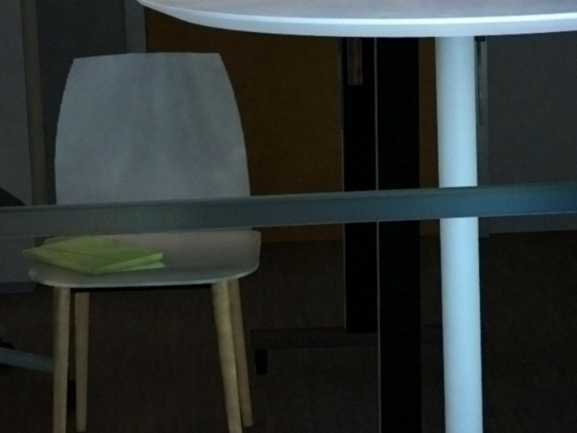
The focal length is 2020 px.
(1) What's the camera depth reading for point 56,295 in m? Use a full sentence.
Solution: The distance between the camera and point 56,295 comes out to 3.84 meters.
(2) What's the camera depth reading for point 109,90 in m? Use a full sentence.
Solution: The distance between the camera and point 109,90 comes out to 4.20 meters.
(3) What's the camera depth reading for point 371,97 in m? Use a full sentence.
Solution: The distance between the camera and point 371,97 comes out to 4.52 meters.
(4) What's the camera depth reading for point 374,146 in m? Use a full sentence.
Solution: The distance between the camera and point 374,146 comes out to 4.54 meters.
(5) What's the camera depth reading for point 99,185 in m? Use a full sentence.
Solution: The distance between the camera and point 99,185 comes out to 4.21 meters.
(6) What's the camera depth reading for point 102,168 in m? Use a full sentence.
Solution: The distance between the camera and point 102,168 comes out to 4.21 meters.
